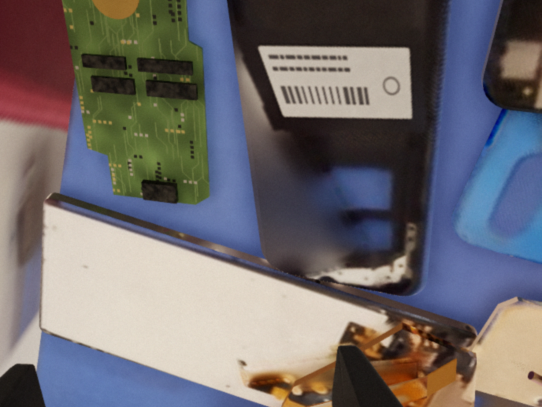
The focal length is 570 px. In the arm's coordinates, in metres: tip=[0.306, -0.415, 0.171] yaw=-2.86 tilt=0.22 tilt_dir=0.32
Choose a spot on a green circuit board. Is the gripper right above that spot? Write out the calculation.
Green circuit board: pixel (136, 112)
Spot straight below the gripper: (273, 133)
Error right in the image ≈ -0.045 m
Error up in the image ≈ 0.000 m
Image right, in the arm's axes = (cos(yaw), sin(yaw)) = (cos(-2.86), sin(-2.86)) = (-0.961, -0.278)
Image up, in the arm's axes = (-sin(yaw), cos(yaw)) = (0.278, -0.961)
Move = error right · image right + error up · image up = -0.045 · (-0.961, -0.278) + 0.000 · (0.278, -0.961) = (0.043, 0.013) m
New position = tip + move = (0.306, -0.415) + (0.043, 0.013) = (0.349, -0.402) m
Distance to move = √(0.043² + 0.013²) = 0.045 m
Lined up (within 0.02 m)? 0.045 ≥ 0.02, so no
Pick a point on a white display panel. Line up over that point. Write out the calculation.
White display panel: pixel (146, 313)
Spot straight below the gripper: (273, 133)
Error right in the image ≈ -0.049 m
Error up in the image ≈ -0.087 m
Image right, in the arm's axes = (cos(yaw), sin(yaw)) = (cos(-2.86), sin(-2.86)) = (-0.961, -0.278)
Image up, in the arm's axes = (-sin(yaw), cos(yaw)) = (0.278, -0.961)
Move = error right · image right + error up · image up = -0.049 · (-0.961, -0.278) + (-0.087) · (0.278, -0.961) = (0.023, 0.097) m
New position = tip + move = (0.306, -0.415) + (0.023, 0.097) = (0.329, -0.318) m
Distance to move = √(0.023² + 0.097²) = 0.100 m
Lined up to begin with (within 0.02 m)? 0.100 ≥ 0.02, so no
